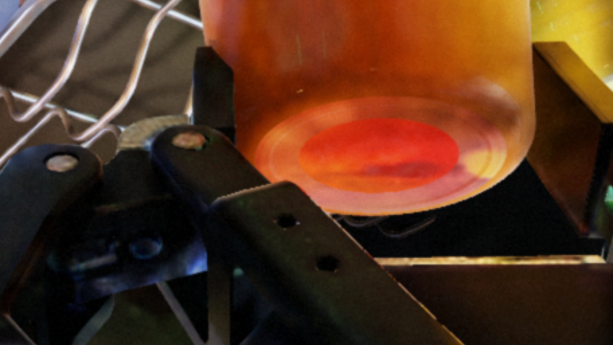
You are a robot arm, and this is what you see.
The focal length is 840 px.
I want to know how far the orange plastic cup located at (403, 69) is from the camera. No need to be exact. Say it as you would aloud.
fourteen centimetres
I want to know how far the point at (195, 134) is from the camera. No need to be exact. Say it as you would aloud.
twelve centimetres
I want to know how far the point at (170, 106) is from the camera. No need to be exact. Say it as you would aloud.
forty-four centimetres
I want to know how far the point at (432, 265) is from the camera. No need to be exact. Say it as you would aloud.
eleven centimetres
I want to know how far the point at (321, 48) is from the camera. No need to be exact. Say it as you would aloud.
fourteen centimetres
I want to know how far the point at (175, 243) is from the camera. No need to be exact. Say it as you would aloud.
thirteen centimetres
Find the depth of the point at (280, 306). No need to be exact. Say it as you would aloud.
nine centimetres
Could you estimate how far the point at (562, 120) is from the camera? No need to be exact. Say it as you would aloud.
fifteen centimetres
